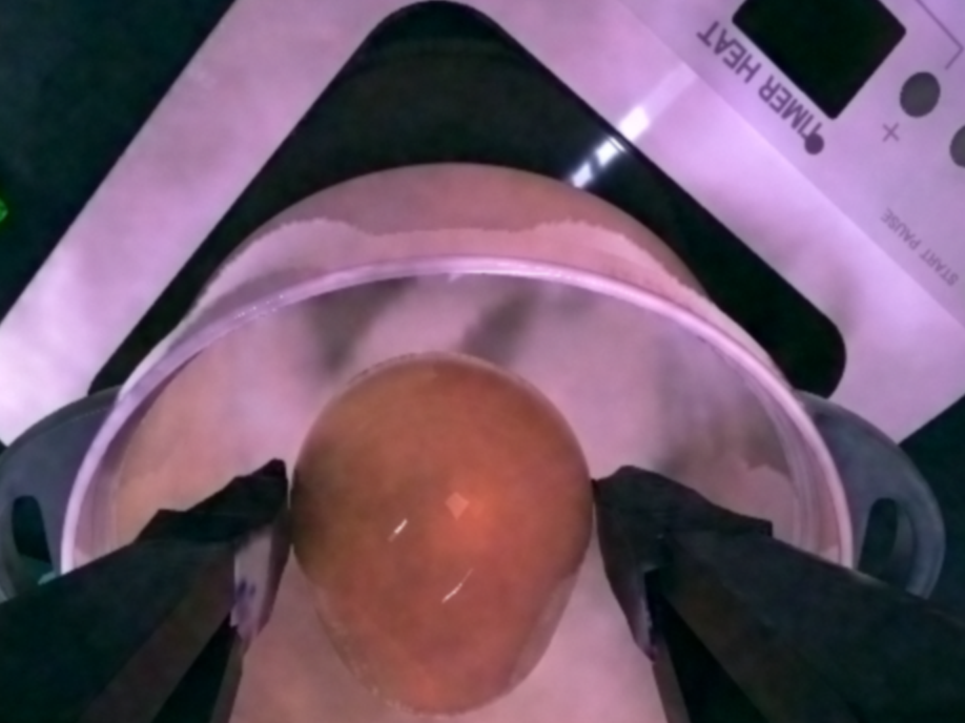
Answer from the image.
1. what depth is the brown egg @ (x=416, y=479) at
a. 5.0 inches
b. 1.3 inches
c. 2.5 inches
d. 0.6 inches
a
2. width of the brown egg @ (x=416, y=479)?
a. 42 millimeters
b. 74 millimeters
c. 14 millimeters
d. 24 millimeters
a
